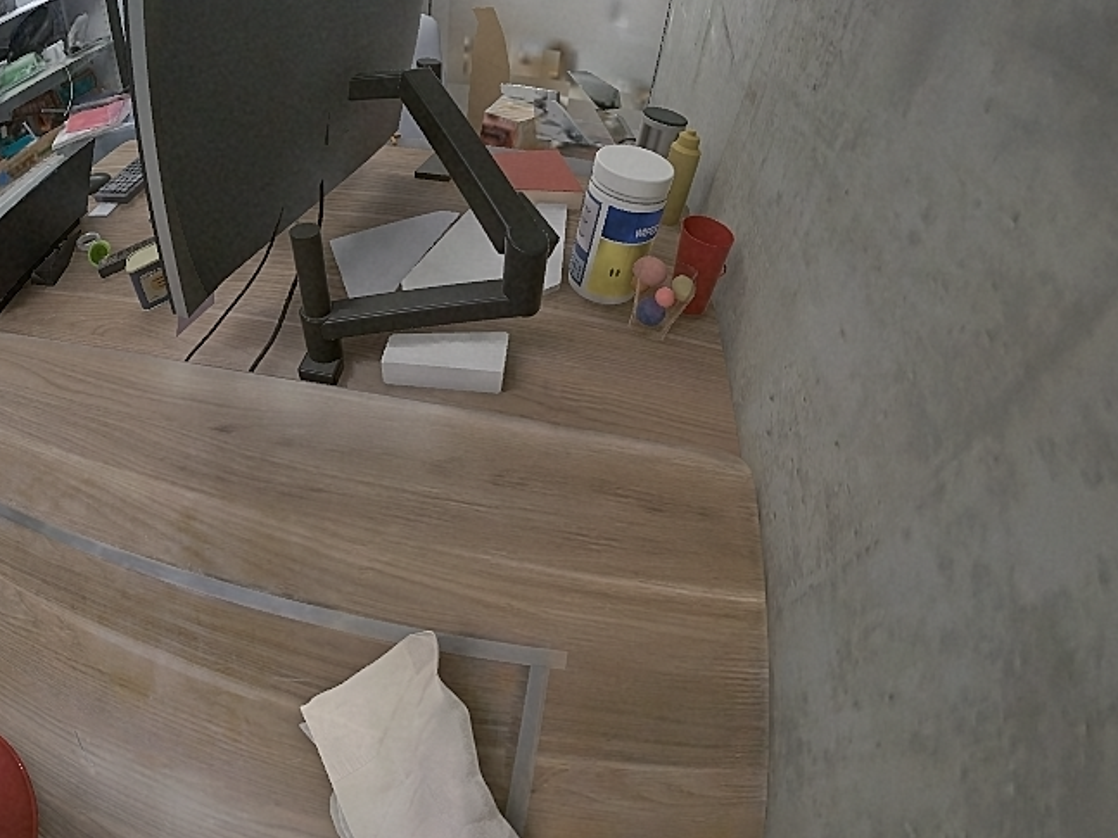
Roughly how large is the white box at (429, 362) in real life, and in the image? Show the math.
True size ≈ 14.4 cm
Edge pixels: (381, 362), (504, 362)
Size in pixels = 504 − 381 = 123 px
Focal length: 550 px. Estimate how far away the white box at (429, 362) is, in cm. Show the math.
Depth = focal length × true size ÷ size in pixels = 550 × 14.4 ÷ 123 = 64.4 cm
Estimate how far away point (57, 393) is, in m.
0.575
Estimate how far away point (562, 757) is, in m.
0.384
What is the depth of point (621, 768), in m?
0.379
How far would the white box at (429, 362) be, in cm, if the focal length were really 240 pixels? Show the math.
Depth = focal length × true size ÷ size in pixels = 240 × 14.4 ÷ 123 = 28.1 cm
